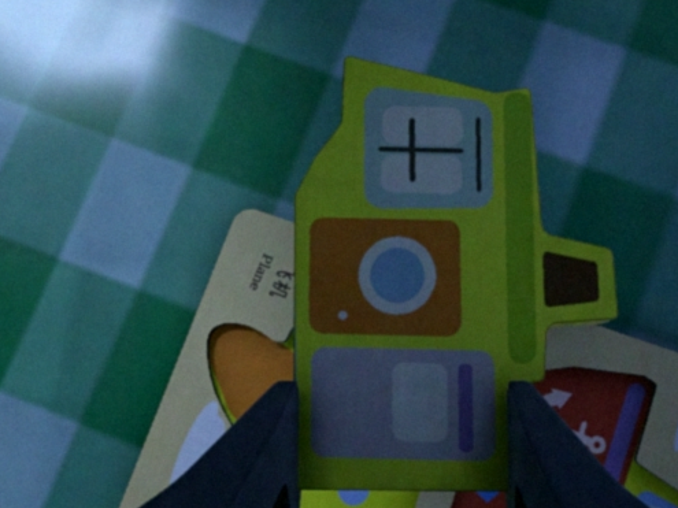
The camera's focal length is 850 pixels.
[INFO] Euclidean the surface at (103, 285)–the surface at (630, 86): 6.1 inches
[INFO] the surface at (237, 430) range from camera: 4.0 inches
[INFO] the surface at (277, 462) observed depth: 4.1 inches
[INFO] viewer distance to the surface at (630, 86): 9.2 inches
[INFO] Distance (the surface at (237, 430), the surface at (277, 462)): 0.3 inches
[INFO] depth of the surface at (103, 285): 9.4 inches
